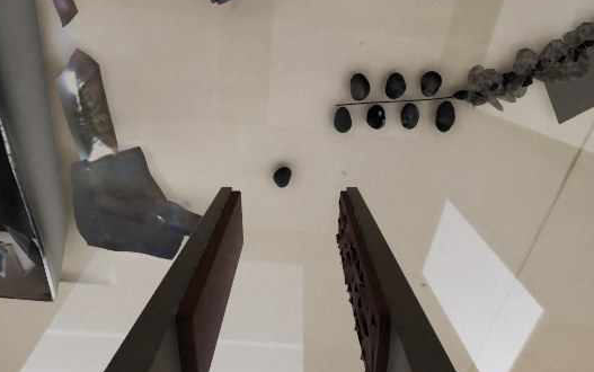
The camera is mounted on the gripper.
### Can you tell if pixel (26, 170) is more than 35 cm away from the camera? Answer yes or no.
no

### Which is further into the scene, pixel (307, 330) or the shiny grey-brown scrap seen at (79, 114)? Reply in plain English.
Comparing how far pixel (307, 330) and the shiny grey-brown scrap seen at (79, 114) are from the camera, the farther is pixel (307, 330).

### Check whether the distance from the camera to the dark grey scrap seen at (117, 207) is below 20 cm. Answer yes or no.
no

### What distance is pixel (533, 143) from the camera at? Reply in plain English.
The distance from the camera to pixel (533, 143) comes out to 24.7 cm.

### how far between the dark grey scrap seen at (117, 207) and pixel (307, 330)
Reply in plain English.
distance from the dark grey scrap seen at (117, 207) to pixel (307, 330) is roughly 20.9 cm

### From where this photo was taken, how far away is pixel (309, 249)? Reply in plain English.
From where the picture was taken, pixel (309, 249) is about 29.7 cm away.

### Let me check the distance from pixel (533, 143) to the shiny grey-brown scrap seen at (79, 114). Reply in plain English.
The distance of pixel (533, 143) from the shiny grey-brown scrap seen at (79, 114) is about 31.7 cm.

### How far does pixel (370, 220) sit from pixel (309, 249)? Reply in plain English.
Measured in 3D, the distance from pixel (309, 249) to pixel (370, 220) is 21.1 cm.

